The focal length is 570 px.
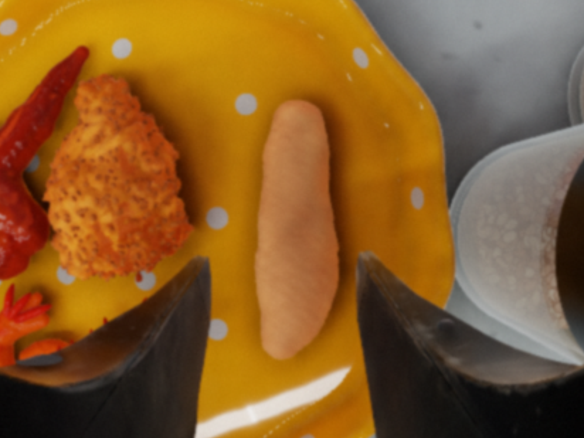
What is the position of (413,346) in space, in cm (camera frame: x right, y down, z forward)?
(2.0, 2.1, 8.9)

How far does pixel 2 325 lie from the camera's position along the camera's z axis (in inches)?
6.79

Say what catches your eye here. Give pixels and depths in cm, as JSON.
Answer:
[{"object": "pale orange sausage", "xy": [281, 254], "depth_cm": 17.0}]

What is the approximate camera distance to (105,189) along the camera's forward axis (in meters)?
0.157

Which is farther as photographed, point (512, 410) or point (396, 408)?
point (396, 408)

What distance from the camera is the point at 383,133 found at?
181 mm

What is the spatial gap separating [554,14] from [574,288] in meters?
0.136

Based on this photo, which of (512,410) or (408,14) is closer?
(512,410)

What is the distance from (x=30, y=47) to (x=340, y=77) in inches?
4.34

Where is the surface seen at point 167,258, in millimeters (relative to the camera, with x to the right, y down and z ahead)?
(-41, 13, 182)

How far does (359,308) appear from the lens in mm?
141

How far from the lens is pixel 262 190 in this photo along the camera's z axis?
17.5cm

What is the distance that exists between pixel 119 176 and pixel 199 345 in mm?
56

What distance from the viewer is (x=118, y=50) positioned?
0.181m

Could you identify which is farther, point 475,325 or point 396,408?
point 475,325

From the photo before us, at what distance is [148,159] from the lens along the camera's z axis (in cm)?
16.0

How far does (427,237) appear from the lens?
0.563ft
